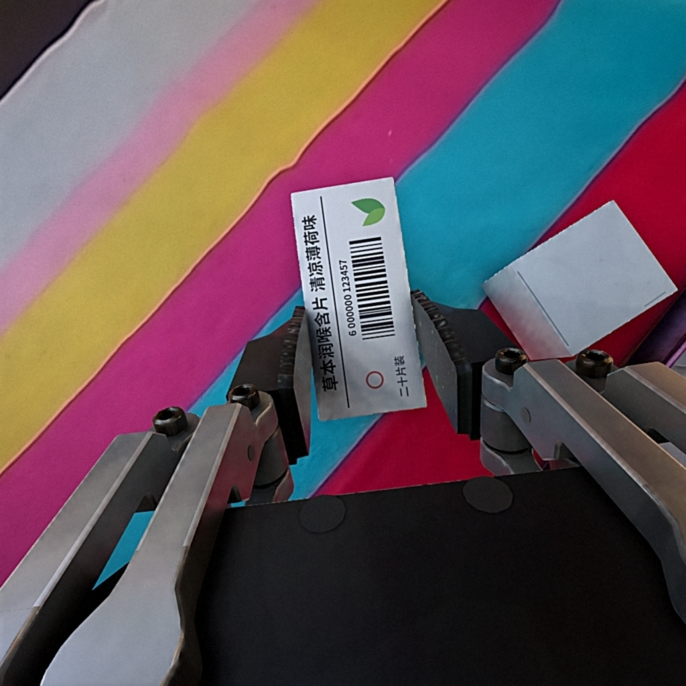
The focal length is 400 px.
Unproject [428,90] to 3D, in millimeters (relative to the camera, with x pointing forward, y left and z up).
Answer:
(187, -40, 118)

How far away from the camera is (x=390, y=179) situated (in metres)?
0.127

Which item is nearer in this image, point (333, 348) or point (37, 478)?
point (333, 348)

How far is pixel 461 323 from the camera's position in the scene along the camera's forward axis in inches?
3.84

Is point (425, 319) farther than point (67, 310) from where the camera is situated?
No

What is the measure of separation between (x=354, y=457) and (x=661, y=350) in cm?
13.9

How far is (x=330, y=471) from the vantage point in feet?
0.568

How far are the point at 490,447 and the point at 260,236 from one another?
142 mm

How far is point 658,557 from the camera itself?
0.131 feet

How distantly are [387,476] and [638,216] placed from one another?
159mm

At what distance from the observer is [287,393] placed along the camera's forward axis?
0.267ft

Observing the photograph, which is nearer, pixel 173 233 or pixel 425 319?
pixel 425 319

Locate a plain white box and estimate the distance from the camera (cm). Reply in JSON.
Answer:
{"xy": [592, 274], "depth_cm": 14.2}

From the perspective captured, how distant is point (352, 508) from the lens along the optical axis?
0.163 feet

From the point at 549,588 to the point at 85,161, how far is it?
0.233m

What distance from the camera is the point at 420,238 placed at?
179mm

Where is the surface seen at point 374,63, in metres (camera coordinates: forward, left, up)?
(0.188, -0.015, 0.131)

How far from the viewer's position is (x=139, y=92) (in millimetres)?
191
